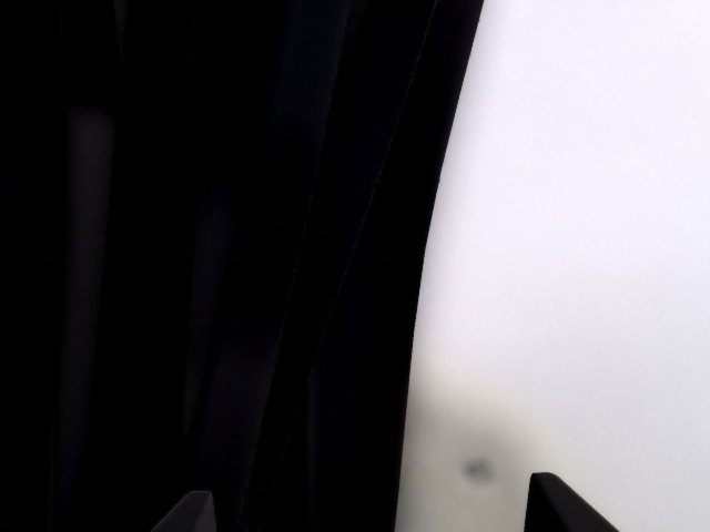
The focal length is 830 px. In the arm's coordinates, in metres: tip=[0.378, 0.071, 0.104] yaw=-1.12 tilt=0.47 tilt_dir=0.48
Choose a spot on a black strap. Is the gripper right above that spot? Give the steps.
Black strap: at (283, 104)
Spot straight below the gripper: (369, 390)
Offset right in the image ≈ -0.022 m
Offset up in the image ≈ 0.074 m
Image right, in the arm's axes = (cos(yaw), sin(yaw)) = (cos(-1.12), sin(-1.12)) = (0.436, -0.900)
Image up, in the arm's axes = (-sin(yaw), cos(yaw)) = (0.900, 0.436)
Move = offset right * image right + offset up * image up = -0.022 * (0.436, -0.900) + 0.074 * (0.900, 0.436) = (0.057, 0.052) m
Goal = tip + move = (0.378, 0.071) + (0.057, 0.052) = (0.435, 0.123) m
Length of the move = sqrt(0.057^2 + 0.052^2) = 0.077 m
Lined up (within 0.02 m)? 0.077 >= 0.02, so no
